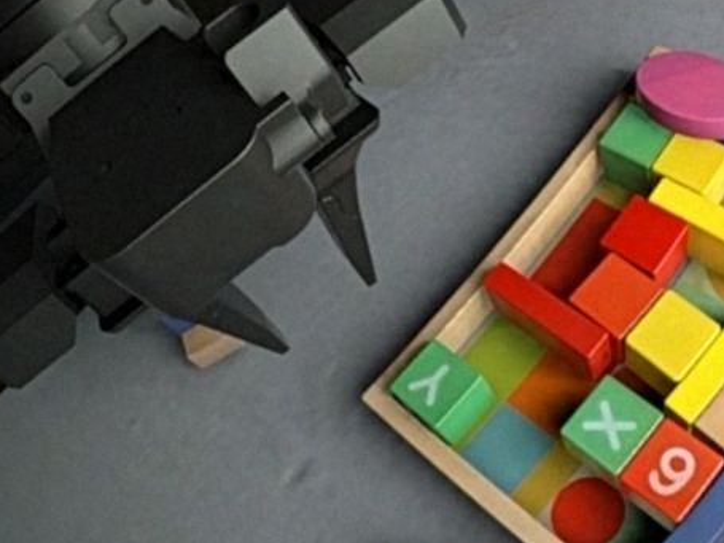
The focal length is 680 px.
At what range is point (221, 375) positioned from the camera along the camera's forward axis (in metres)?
0.36

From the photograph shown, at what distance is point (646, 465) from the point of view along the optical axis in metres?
0.23

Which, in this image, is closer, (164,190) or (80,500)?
(164,190)

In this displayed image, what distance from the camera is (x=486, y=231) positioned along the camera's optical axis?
34.4 centimetres

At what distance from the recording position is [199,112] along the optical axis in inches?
5.40

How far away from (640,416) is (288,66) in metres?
0.18

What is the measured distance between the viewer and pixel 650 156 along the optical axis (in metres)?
0.28

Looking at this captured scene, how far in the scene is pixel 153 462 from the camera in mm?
349

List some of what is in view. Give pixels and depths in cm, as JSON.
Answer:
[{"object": "long red block", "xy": [522, 303], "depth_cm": 27.7}, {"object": "yellow cube", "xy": [688, 156], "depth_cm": 27.7}, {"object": "green cube", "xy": [600, 425], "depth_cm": 24.0}, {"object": "magenta round block", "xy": [685, 91], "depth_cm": 27.6}]

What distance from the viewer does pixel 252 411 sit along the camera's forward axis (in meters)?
0.34

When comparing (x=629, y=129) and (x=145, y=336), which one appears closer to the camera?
(x=629, y=129)

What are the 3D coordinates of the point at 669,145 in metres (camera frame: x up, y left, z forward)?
(0.054, -0.141, 0.283)

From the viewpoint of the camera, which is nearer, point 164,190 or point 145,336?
point 164,190

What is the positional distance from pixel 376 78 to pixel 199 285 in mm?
83

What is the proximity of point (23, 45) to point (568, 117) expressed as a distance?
0.954 ft

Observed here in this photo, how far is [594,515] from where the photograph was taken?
251 mm

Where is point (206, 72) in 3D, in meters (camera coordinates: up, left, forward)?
(0.044, 0.034, 0.142)

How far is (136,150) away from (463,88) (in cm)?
29.5
